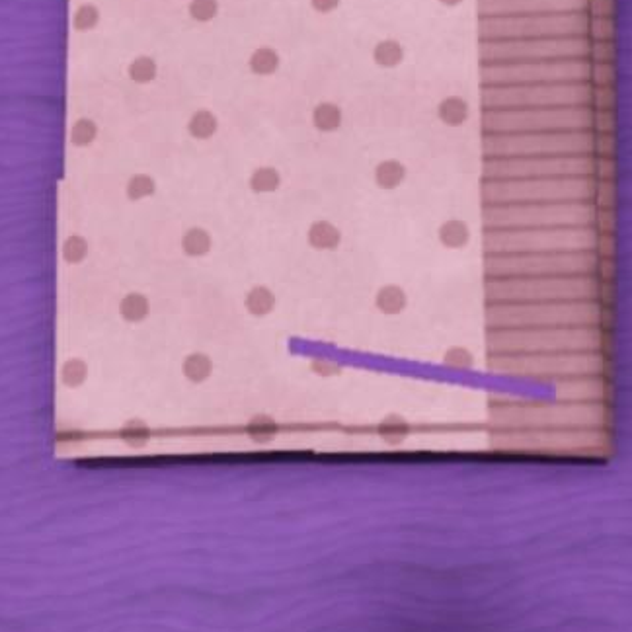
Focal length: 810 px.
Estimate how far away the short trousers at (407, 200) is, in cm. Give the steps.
Actual size ~ 16.0 cm
Endpoints: (56, 200), (616, 200)
Size in the image = 616 - 56 = 560 px
Distance = focal length * actual size / size in the image = 810 * 16.0 / 560 = 23.1 cm
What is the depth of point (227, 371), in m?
0.226
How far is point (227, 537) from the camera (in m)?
0.239
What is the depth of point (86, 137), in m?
0.237
